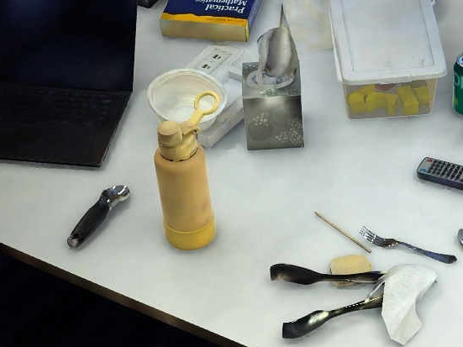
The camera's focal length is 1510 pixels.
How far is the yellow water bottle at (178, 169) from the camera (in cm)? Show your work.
True span ≈ 9.0 cm
Edges: (155, 169), (207, 170)
Span in the image = √((207 - 155)² + (170 - 169)²) = 52 px
Depth = focal length × true span / span in the image = 1510 × 9.0 / 52 = 261.3 cm
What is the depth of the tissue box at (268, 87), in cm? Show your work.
True span ≈ 11.0 cm
Edges: (242, 89), (300, 86)
Span in the image = √((300 - 242)² + (89 - 86)²) = 58 px
Depth = focal length × true span / span in the image = 1510 × 11.0 / 58 = 286.4 cm
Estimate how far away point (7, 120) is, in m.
2.985
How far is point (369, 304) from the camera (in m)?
2.588
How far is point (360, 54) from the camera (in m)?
2.926
